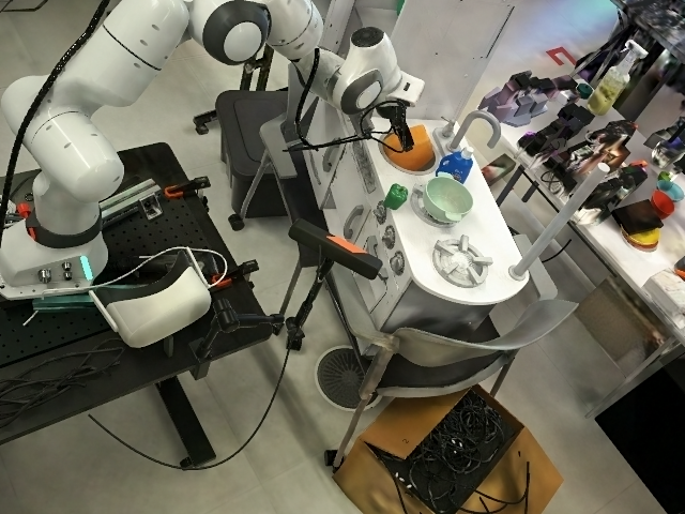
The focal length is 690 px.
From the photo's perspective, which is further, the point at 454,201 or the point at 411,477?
the point at 411,477

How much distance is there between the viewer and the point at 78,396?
130.8 centimetres

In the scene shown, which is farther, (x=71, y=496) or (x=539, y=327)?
(x=71, y=496)

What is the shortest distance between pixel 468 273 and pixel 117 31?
0.88 metres

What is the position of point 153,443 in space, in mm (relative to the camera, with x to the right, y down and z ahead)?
(-558, 551, 2033)

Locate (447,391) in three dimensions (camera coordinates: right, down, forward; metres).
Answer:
(0.288, 0.367, 1.880)

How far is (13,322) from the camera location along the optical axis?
4.410ft

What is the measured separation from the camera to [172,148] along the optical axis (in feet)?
8.97

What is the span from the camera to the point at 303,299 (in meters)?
2.48

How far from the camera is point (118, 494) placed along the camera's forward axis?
192.5cm

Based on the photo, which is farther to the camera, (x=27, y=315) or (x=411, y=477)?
(x=411, y=477)

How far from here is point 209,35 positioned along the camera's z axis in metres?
1.08

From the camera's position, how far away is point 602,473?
7.816 feet

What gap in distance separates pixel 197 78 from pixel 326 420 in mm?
1633

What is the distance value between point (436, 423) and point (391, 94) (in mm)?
890

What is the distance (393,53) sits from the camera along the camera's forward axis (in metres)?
1.45

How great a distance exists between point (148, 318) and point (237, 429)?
0.97 metres
